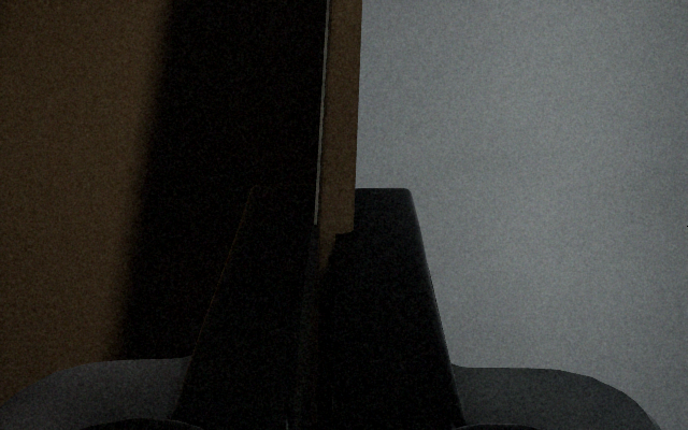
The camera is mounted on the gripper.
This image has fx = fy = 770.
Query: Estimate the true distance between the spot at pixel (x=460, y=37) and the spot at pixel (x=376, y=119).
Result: about 1.4 inches
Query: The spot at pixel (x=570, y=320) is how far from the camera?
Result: about 7.6 inches
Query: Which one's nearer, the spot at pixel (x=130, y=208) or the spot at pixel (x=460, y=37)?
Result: the spot at pixel (x=130, y=208)
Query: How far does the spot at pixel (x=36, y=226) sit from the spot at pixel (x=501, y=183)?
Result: about 4.7 inches
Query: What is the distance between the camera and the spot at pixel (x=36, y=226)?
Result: about 7.4 inches
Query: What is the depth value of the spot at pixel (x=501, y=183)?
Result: about 8.1 inches
